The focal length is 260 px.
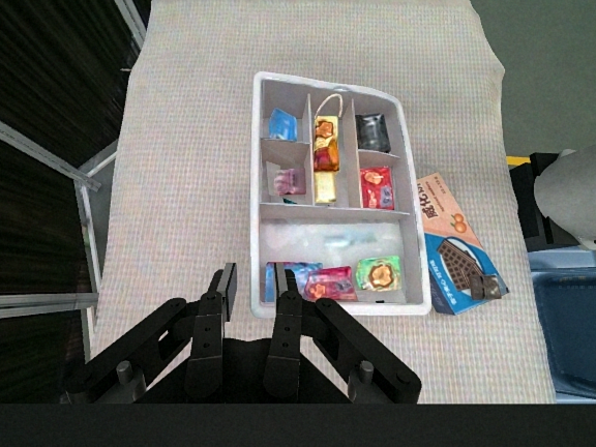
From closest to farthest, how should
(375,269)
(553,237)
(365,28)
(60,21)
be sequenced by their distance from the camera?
1. (375,269)
2. (553,237)
3. (365,28)
4. (60,21)

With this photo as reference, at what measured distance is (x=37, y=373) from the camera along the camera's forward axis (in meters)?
0.663

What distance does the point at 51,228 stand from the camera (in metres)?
0.814

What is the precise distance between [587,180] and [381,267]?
433 mm

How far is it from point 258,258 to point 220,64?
1.628 feet

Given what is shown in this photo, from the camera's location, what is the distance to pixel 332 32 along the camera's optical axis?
1.878ft

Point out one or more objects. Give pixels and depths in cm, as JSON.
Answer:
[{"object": "green packet", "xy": [379, 273], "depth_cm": 25.1}, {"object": "small brown packet", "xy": [503, 292], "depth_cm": 42.8}]

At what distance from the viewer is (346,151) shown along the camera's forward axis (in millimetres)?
285

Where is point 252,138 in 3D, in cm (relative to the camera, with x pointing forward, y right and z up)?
(21.9, -4.0, 7.2)

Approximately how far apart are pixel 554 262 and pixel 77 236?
165.3cm

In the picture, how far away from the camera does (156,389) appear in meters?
0.089

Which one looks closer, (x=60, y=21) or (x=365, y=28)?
(x=365, y=28)

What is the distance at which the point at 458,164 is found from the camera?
529 millimetres

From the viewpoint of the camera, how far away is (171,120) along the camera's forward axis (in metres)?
0.479

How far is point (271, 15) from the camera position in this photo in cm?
56.6

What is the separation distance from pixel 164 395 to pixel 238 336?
0.341m

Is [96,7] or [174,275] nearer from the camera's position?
[174,275]

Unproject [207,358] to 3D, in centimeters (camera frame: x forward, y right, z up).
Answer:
(9.4, -3.5, -5.1)
